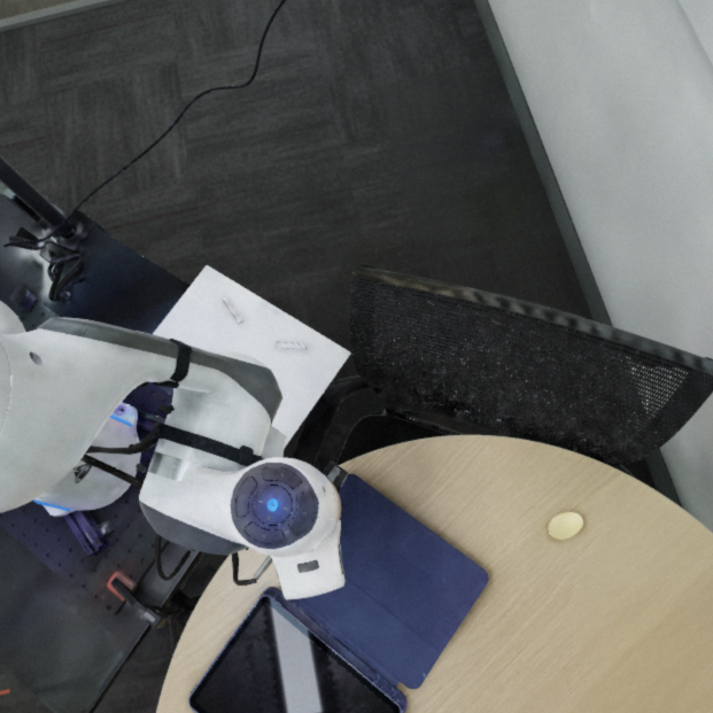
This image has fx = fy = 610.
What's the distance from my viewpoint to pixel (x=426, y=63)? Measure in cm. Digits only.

206.4

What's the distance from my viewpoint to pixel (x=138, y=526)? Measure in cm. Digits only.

90.5

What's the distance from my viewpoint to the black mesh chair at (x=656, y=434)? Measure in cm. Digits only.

82.9

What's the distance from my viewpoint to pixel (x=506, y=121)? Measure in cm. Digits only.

196.1

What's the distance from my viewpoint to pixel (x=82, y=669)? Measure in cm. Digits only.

86.4

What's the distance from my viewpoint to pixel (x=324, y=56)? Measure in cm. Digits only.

211.6

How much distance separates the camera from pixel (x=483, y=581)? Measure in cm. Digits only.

85.5

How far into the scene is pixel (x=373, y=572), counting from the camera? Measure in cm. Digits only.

88.5

